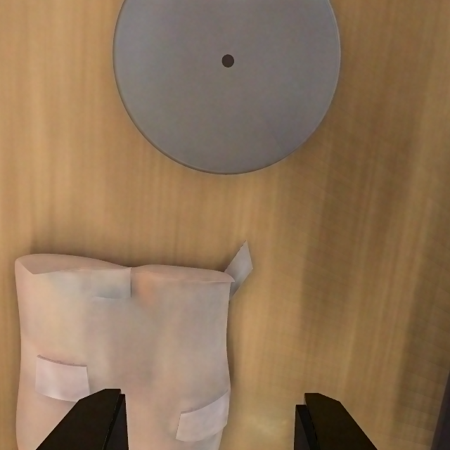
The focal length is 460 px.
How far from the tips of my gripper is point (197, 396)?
1.8 centimetres
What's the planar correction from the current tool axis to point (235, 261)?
right 0.8 centimetres / up 4.2 centimetres
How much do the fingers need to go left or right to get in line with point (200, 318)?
left 0.4 centimetres
